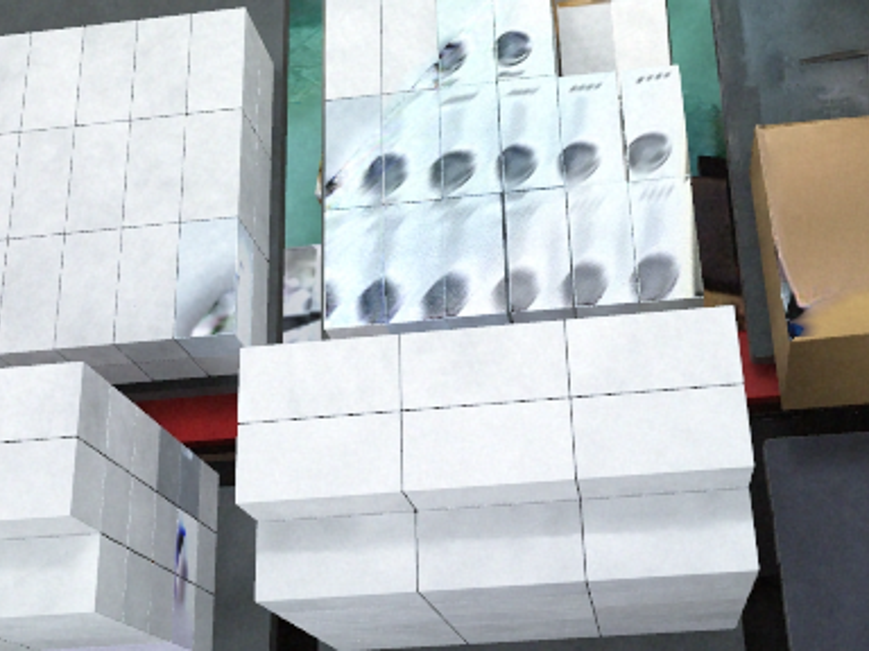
Question: is the white fan box at (659, 125) over 0.11 feet wide
[1] No
[2] Yes
Answer: [2]

Question: depth from camera for the white box at (234, 44)
[1] 3 feet
[2] 8 feet
[3] 5 feet
Answer: [3]

